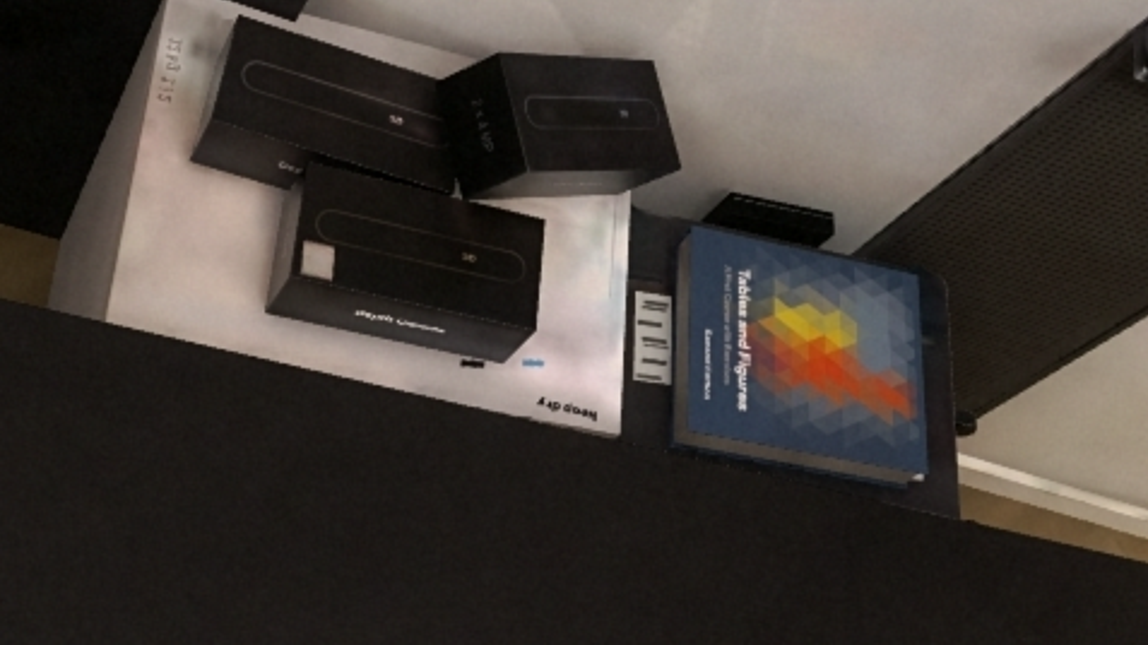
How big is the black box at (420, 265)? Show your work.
Actual size ~ 21.0 cm
Endpoints: (277, 235), (539, 291)
Apparent size = sqrt((539 - 277)**2 + (291 - 235)**2) = 268 px
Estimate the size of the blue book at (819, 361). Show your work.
Actual size ~ 24.2 cm
Endpoints: (671, 334), (923, 380)
Apparent size = sqrt((923 - 671)**2 + (380 - 334)**2) = 256 px
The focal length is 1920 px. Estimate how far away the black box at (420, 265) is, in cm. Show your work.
Depth = focal length * actual size / apparent size = 1920 * 21.0 / 268 = 150.4 cm
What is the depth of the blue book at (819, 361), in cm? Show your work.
Depth = focal length * actual size / apparent size = 1920 * 24.2 / 256 = 181.5 cm
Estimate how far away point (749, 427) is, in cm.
168.4
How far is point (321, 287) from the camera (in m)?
1.465
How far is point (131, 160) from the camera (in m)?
1.556
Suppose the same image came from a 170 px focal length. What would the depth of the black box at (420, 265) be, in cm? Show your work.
Depth = focal length * actual size / apparent size = 170 * 21.0 / 268 = 13.3 cm
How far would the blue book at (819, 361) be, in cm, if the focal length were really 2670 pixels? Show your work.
Depth = focal length * actual size / apparent size = 2670 * 24.2 / 256 = 252.4 cm
